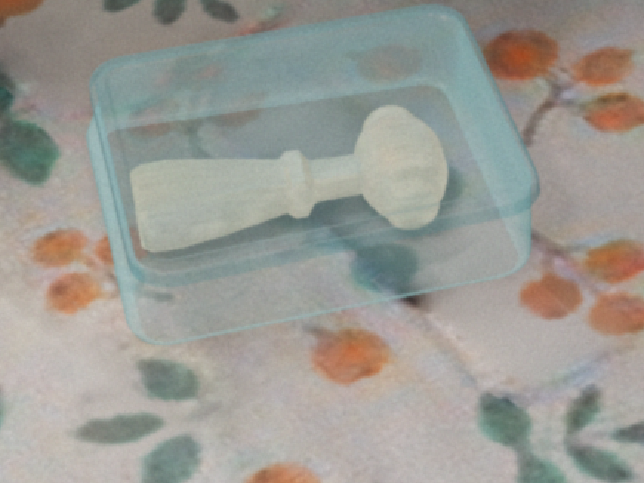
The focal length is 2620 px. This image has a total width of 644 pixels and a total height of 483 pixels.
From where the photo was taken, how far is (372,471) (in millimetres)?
831

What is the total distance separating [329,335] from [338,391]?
27 millimetres

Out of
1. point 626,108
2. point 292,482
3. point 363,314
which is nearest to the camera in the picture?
point 292,482

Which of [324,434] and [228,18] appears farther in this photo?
[228,18]

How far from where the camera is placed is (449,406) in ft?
2.79

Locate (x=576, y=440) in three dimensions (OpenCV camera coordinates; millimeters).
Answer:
(81, 63, 834)

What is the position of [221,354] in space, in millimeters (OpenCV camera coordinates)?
(-34, 38, 875)

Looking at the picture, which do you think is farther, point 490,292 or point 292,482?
point 490,292

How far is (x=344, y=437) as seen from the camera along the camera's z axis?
0.84 metres

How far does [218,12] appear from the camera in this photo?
3.331 feet

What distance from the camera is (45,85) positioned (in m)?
0.99

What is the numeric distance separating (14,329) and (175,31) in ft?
0.55

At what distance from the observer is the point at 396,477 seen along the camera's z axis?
828mm

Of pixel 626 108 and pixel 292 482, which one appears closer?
pixel 292 482

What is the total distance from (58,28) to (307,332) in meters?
0.20

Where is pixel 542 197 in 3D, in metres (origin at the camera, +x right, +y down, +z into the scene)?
(0.077, -0.015, 0.921)

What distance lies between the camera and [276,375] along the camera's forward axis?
0.87 meters

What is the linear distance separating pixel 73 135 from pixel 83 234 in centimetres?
5.6

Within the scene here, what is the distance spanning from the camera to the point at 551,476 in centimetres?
82.4

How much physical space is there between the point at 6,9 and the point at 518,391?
0.960 feet

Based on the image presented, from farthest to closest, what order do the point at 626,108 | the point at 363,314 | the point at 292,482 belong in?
the point at 626,108 > the point at 363,314 > the point at 292,482

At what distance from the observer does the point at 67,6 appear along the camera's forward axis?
3.365 ft

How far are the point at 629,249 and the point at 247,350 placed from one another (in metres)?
0.14
